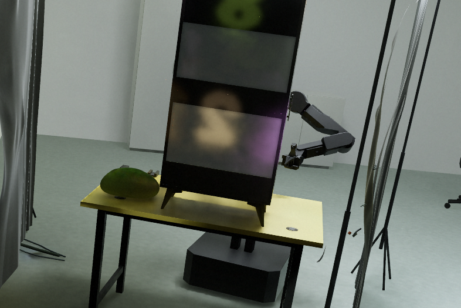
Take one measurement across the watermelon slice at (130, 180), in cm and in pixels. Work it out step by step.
Real size ≈ 16.4 cm
Edges: (128, 197), (132, 167)
Size in pixels = √((132 - 128)² + (197 - 167)²) = 30 px
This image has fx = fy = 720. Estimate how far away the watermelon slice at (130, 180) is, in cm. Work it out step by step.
Depth = focal length · real size / size in pixels = 720 · 16.4 / 30 = 393.6 cm
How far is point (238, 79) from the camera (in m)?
3.313
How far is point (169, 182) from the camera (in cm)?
352.5
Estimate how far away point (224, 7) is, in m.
3.226
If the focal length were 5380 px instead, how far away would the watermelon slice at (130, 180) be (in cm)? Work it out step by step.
Depth = focal length · real size / size in pixels = 5380 · 16.4 / 30 = 2941.1 cm
